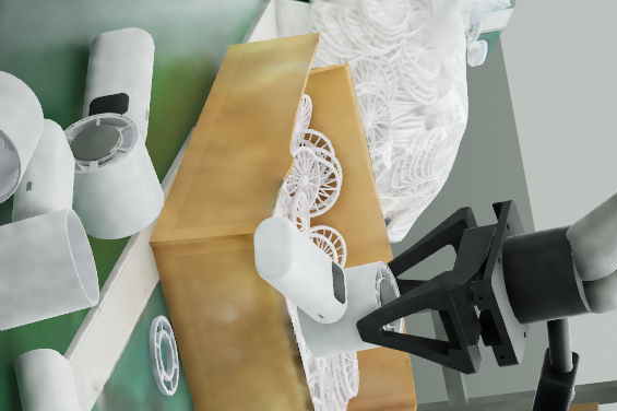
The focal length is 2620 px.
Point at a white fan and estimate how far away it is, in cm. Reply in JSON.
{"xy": [295, 274], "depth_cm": 158.7}
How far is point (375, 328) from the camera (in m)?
1.665
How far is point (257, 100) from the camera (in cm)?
189.6
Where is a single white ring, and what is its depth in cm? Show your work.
Pixel: (167, 342)
Edges: (159, 316), (169, 395)
Size in pixels = √((169 − 159)² + (395 − 316)²) = 80 px
Real size ≈ 5.2 cm
Distance = focal length × real size / size in pixels = 2620 × 5.2 / 80 = 170.3 cm
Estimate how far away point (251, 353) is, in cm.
174.9
